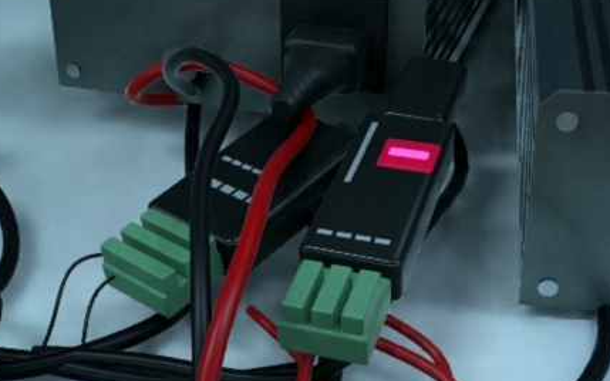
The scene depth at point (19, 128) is 36 cm.
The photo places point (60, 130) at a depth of 36 cm.
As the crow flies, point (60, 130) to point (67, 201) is 5 cm.
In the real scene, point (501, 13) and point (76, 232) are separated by 21 cm, point to point.
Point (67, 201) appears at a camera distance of 32 cm.
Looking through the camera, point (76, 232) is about 31 cm away.
